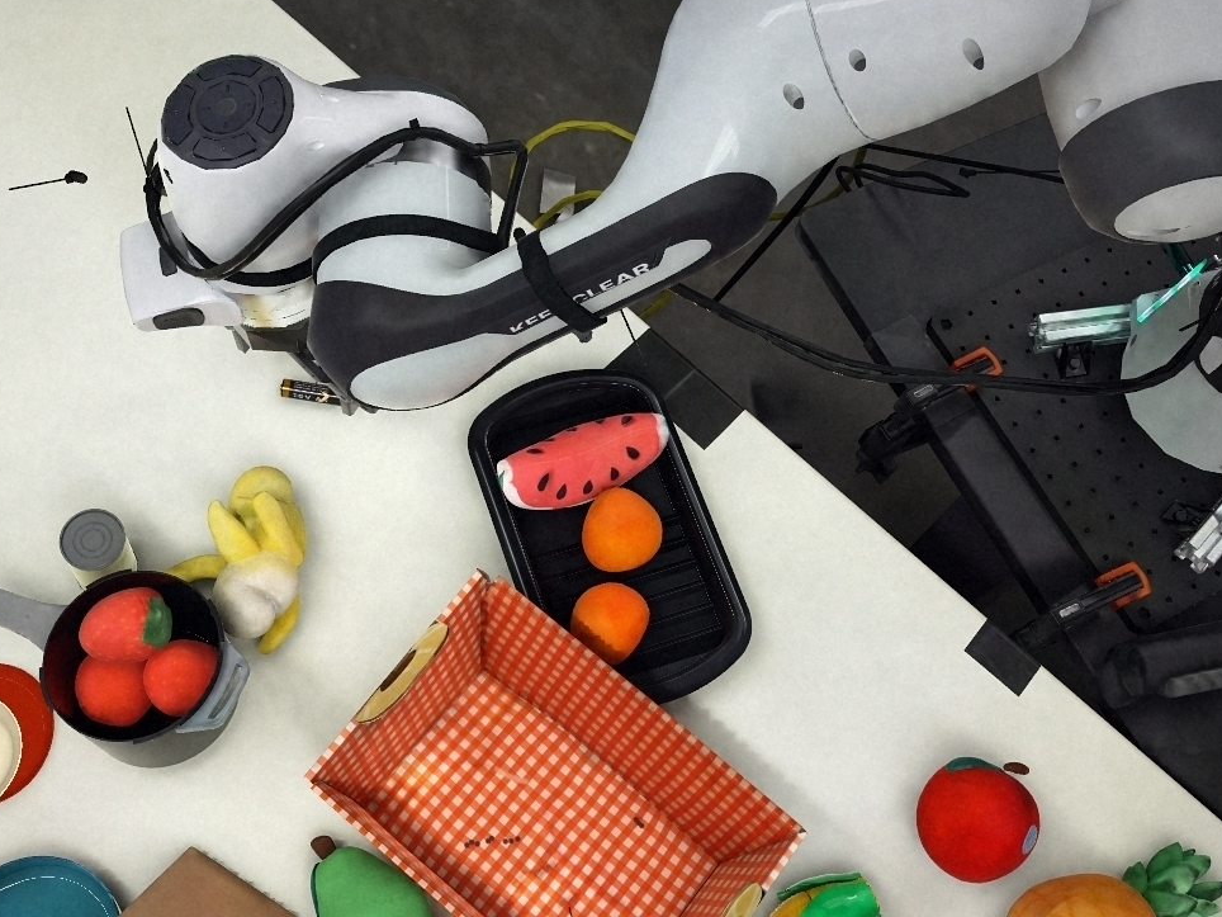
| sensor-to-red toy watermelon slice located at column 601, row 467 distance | 1055 millimeters |
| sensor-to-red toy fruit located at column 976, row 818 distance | 955 millimeters |
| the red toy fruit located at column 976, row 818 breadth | 80 millimeters |
